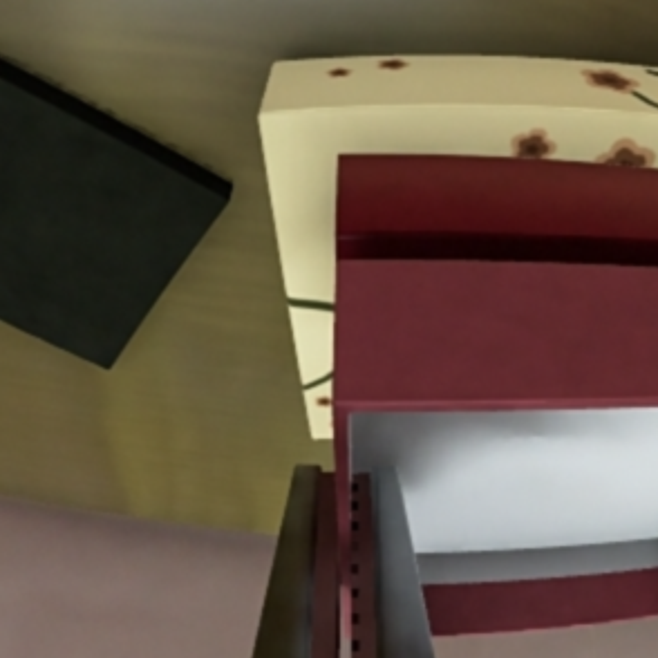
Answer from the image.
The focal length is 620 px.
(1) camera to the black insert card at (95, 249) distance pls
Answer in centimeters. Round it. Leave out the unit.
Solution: 15
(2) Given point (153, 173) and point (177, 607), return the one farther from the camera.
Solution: point (177, 607)
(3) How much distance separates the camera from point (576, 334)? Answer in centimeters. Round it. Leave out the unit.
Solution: 6
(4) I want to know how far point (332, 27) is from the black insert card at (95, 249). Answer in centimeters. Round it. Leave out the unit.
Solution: 8
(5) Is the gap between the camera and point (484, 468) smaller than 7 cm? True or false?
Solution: false
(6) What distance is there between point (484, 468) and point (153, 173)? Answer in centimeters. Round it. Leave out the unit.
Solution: 10
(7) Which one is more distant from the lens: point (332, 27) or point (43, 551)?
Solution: point (43, 551)
